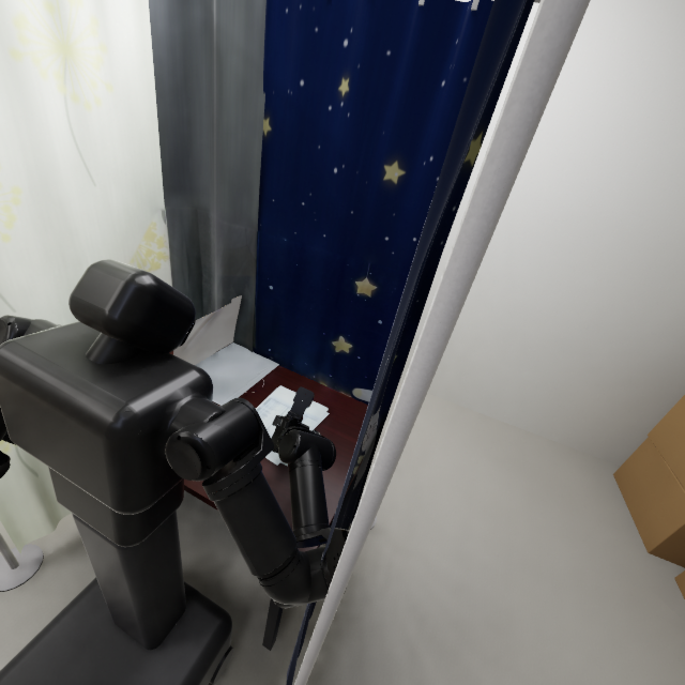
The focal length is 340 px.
[INFO] lens-to-spot at column 136, row 424 distance: 1.6 ft.
[INFO] camera range to the spot at column 393, row 226: 3.3 ft.
[INFO] the spot at column 420, row 573 depth from viewpoint: 5.0 ft.
[INFO] the spot at column 26, row 557 vs the spot at column 484, row 534 farther: The spot at column 484, row 534.
[INFO] far object the spot at column 519, row 176 vs the spot at column 491, row 325: The spot at column 491, row 325.
[INFO] real distance the spot at column 26, row 557 to the spot at column 393, row 226: 6.0 ft.
